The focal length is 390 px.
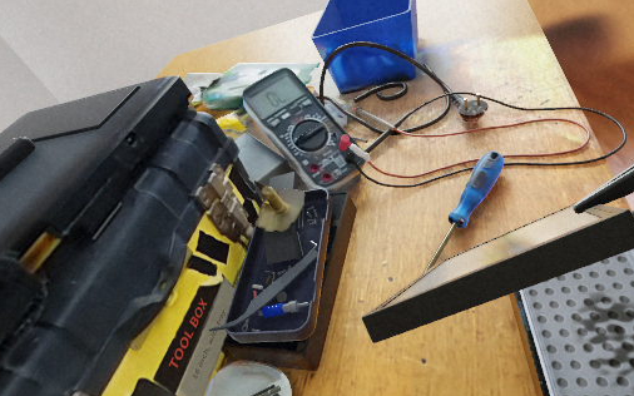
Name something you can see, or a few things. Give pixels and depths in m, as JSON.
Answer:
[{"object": "multimeter", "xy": [292, 127], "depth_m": 0.491}, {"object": "black cable", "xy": [321, 90], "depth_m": 0.629}, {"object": "blue screwdriver", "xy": [483, 181], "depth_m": 0.400}, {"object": "small blue plug", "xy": [265, 311], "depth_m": 0.353}]

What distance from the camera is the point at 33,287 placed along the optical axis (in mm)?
234

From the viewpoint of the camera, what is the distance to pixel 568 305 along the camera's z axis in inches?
10.60

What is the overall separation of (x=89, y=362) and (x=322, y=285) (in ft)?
0.634

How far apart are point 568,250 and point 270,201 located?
306 millimetres

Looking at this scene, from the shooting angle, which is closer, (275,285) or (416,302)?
(416,302)

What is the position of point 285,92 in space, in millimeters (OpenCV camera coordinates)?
(-42, -138, 509)

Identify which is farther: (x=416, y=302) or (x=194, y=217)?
(x=194, y=217)

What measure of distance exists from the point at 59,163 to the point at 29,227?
76 mm

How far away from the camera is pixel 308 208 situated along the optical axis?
1.452 feet

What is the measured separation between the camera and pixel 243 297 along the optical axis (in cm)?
37.7

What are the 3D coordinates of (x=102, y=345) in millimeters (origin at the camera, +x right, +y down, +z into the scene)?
(-143, 98, 261)

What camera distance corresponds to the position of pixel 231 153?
1.323 feet

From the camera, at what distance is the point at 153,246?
1.013ft

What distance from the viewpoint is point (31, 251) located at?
236 mm

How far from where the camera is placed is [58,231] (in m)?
0.251

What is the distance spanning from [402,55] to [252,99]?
9.60 inches

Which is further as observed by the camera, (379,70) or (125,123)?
(379,70)
